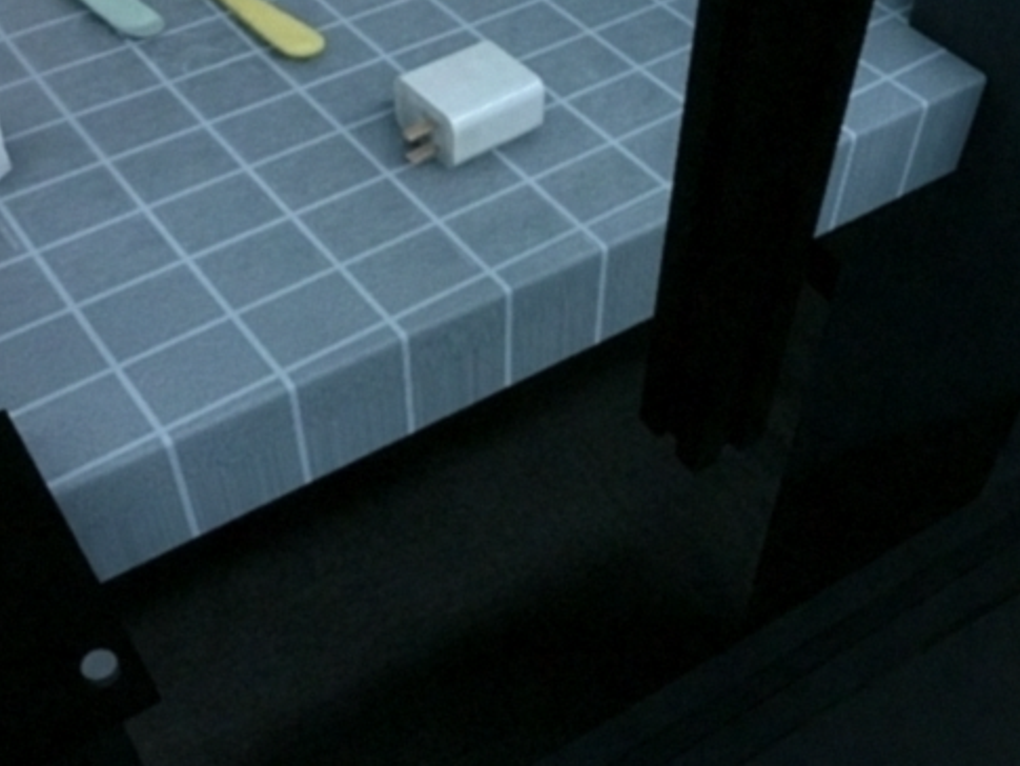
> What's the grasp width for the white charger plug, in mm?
65
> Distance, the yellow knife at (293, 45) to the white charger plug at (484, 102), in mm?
119
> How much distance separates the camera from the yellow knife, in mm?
600
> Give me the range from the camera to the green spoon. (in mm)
613
